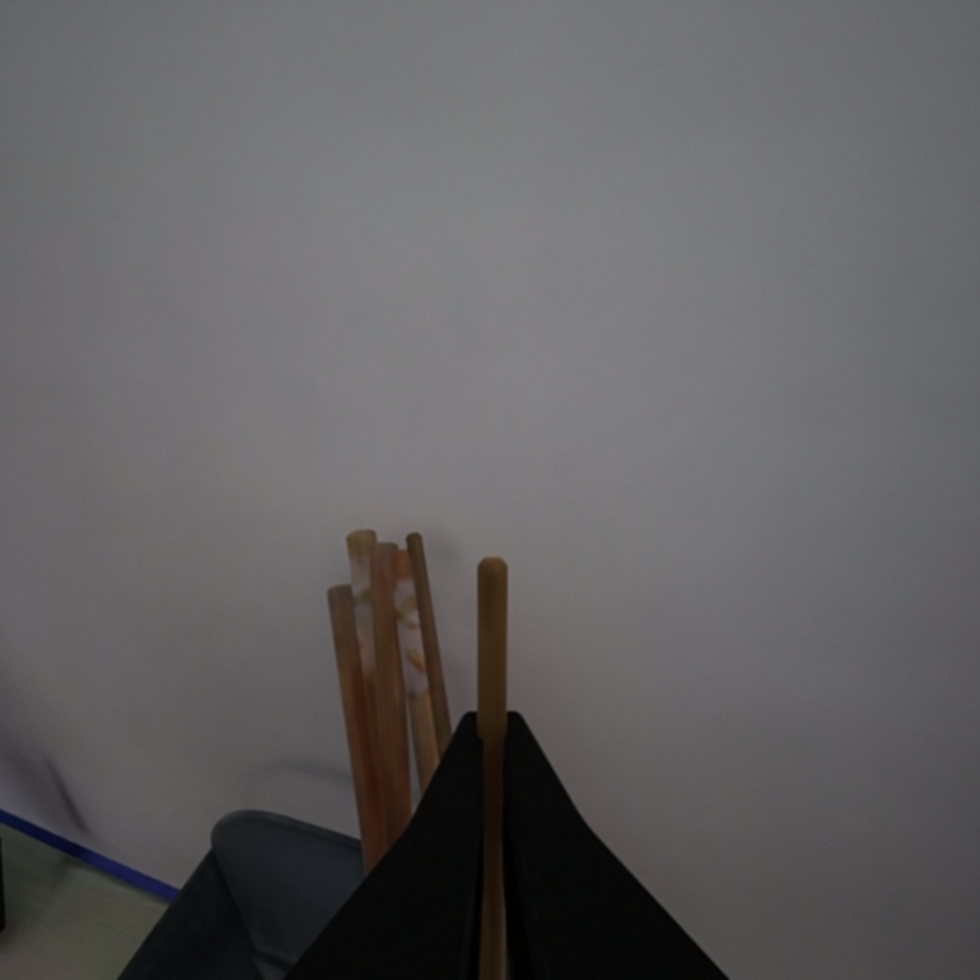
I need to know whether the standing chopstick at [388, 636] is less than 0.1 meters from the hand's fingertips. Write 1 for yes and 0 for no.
1
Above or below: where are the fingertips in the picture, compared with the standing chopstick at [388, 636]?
below
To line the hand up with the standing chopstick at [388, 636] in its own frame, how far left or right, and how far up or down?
left: 0.026 meters and down: 0.014 meters
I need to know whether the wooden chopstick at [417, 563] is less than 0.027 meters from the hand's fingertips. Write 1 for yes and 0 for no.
0
